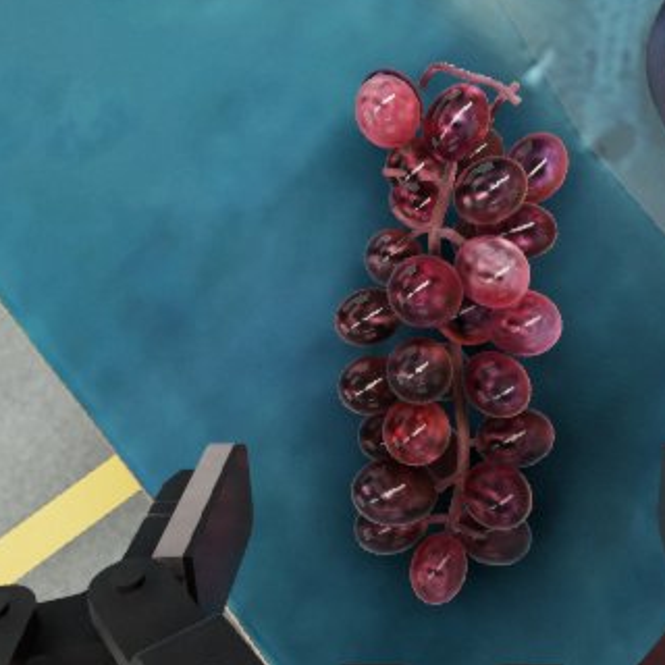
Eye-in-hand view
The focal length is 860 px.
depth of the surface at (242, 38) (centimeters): 29.1
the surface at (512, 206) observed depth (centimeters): 22.7
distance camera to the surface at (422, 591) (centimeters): 24.6
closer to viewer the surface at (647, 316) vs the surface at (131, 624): surface at (131, 624)
